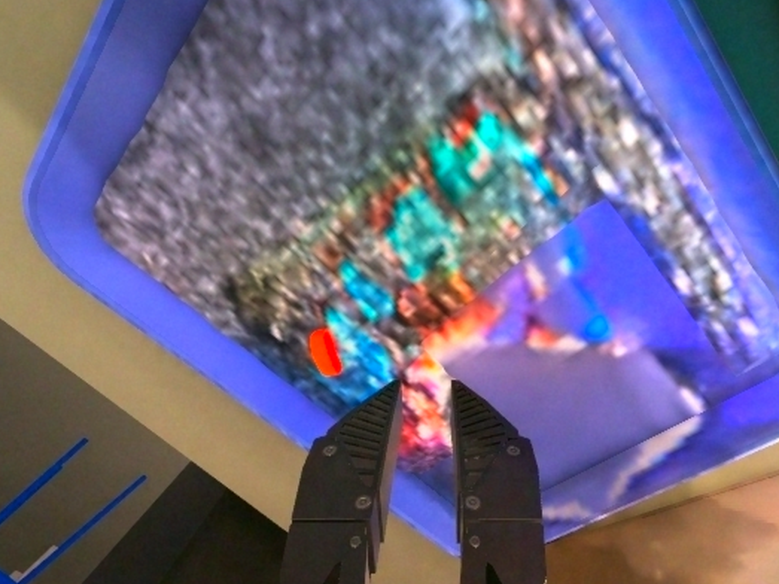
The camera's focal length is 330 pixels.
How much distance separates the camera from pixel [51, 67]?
178 mm

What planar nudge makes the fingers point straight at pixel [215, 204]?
left 124 mm and up 97 mm

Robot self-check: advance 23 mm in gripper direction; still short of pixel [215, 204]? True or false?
true

